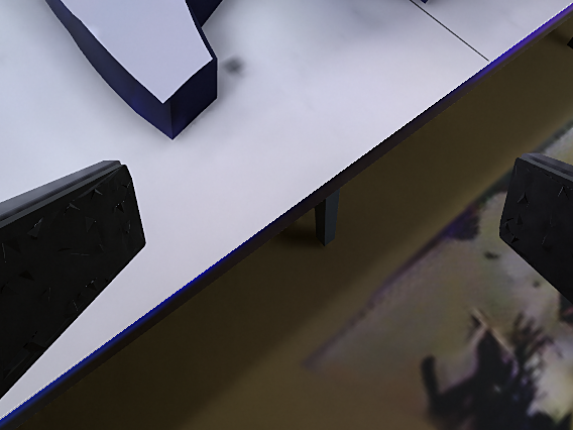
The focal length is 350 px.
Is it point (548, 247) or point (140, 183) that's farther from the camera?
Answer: point (140, 183)
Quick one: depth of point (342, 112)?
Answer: 22.1 cm
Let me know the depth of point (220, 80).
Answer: 23.9 cm
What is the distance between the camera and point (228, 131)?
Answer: 22.3 cm
